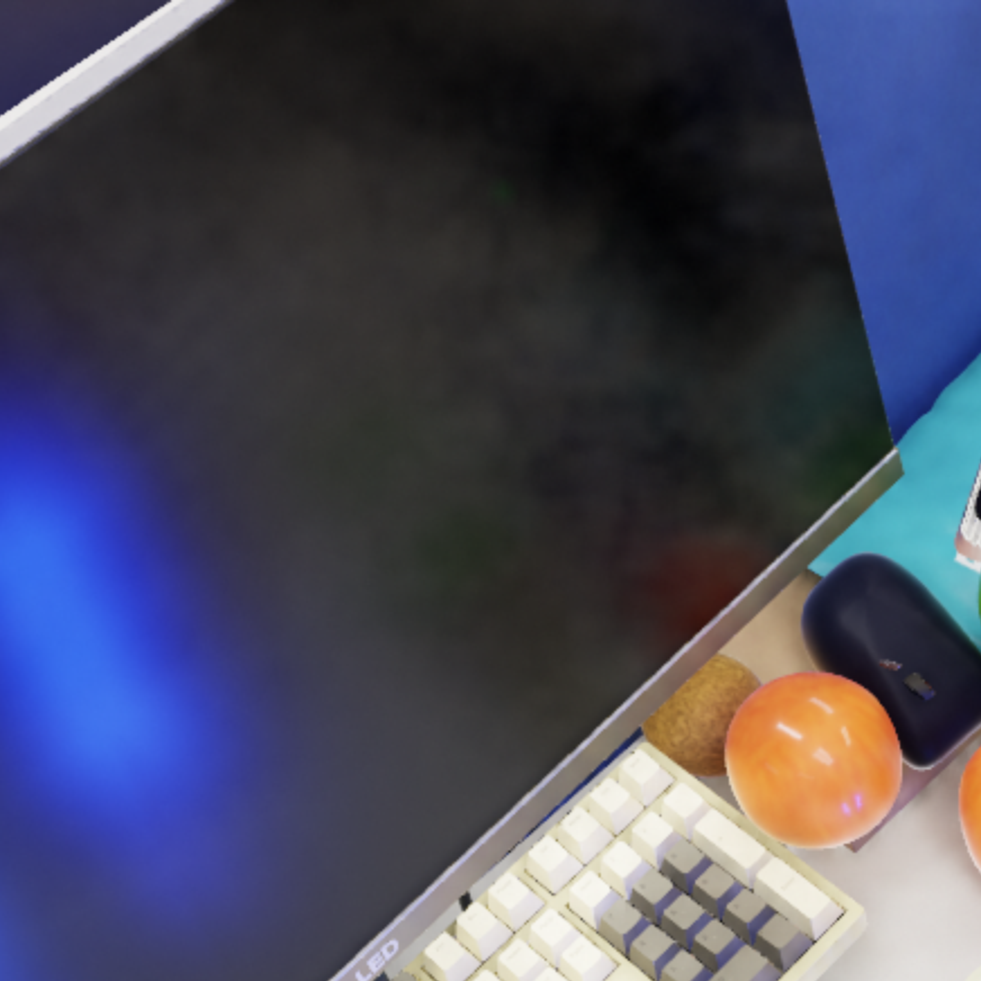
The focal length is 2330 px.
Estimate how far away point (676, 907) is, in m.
0.99
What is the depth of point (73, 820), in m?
0.74
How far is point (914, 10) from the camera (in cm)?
105.6
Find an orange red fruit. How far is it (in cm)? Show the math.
Pixel: (813, 784)
Endpoints: (785, 675), (841, 843)
Apparent size = √((841 - 785)² + (843 - 675)²) = 177 px
True size ≈ 7.5 cm
Distance from the camera = focal length × true size / apparent size = 2330 × 7.5 / 177 = 98.7 cm
